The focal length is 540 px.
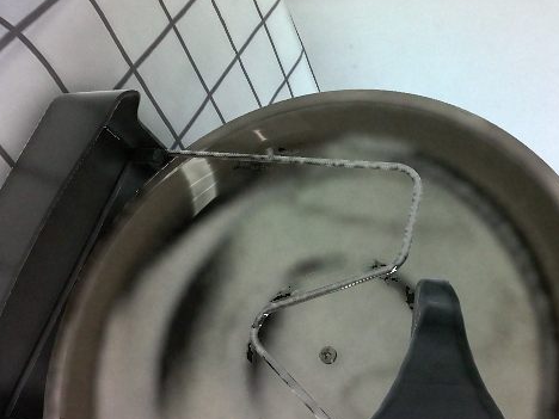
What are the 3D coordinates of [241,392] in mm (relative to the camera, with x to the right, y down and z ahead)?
(-16, 80, 239)

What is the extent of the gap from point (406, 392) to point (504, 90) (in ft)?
1.173

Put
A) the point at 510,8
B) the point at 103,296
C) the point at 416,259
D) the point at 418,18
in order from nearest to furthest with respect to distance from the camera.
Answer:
1. the point at 416,259
2. the point at 103,296
3. the point at 510,8
4. the point at 418,18

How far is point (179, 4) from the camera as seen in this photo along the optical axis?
29.4 cm

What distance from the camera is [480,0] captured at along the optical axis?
33.2 cm

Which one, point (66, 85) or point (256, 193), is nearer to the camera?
point (66, 85)

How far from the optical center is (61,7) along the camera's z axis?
23.2 centimetres

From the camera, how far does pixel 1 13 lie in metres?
0.217

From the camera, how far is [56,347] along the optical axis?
234 mm

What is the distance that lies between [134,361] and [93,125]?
0.361 feet

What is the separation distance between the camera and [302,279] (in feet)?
0.836

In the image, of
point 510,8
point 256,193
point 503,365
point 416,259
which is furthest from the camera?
point 510,8

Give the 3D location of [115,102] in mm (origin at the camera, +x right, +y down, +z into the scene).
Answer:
(-63, -41, 211)

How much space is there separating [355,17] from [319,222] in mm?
187

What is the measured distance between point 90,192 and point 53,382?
8.2cm

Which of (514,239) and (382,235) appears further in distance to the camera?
(382,235)

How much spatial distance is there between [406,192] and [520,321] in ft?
0.244

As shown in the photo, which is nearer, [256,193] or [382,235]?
[382,235]

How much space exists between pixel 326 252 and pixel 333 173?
0.039 m

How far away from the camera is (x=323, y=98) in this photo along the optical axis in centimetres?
24.4

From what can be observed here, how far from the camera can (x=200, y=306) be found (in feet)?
0.857

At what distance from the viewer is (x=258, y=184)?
27.2 centimetres

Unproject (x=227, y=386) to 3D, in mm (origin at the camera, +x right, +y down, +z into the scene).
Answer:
(-23, 78, 240)
